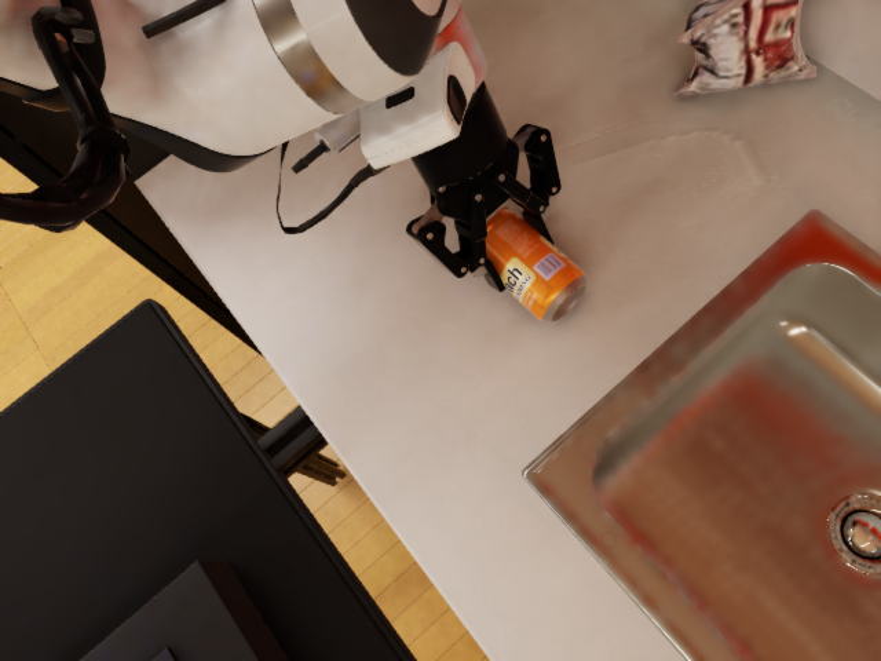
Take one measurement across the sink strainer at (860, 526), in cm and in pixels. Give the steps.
Actual size ~ 4.4 cm
Edge pixels: (860, 509), (860, 557)
Size in the image = 557 - 509 = 48 px
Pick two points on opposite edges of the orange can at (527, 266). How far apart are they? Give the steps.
Actual size ~ 5.5 cm
Edge pixels: (507, 290), (549, 242)
Size in the image = sqrt((549 - 507)**2 + (290 - 242)**2) = 64 px
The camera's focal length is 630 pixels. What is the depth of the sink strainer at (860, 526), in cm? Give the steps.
Distance from the camera = focal length * actual size / size in the image = 630 * 4.4 / 48 = 57.8 cm
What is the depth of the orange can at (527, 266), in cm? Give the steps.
Distance from the camera = focal length * actual size / size in the image = 630 * 5.5 / 64 = 54.1 cm
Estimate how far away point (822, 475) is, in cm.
59.8
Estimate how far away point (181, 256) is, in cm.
83.2
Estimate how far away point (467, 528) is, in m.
0.519
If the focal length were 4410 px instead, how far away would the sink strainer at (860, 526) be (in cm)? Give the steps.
Distance from the camera = focal length * actual size / size in the image = 4410 * 4.4 / 48 = 404.2 cm
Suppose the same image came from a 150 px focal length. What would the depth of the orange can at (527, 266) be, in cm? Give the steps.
Distance from the camera = focal length * actual size / size in the image = 150 * 5.5 / 64 = 12.9 cm
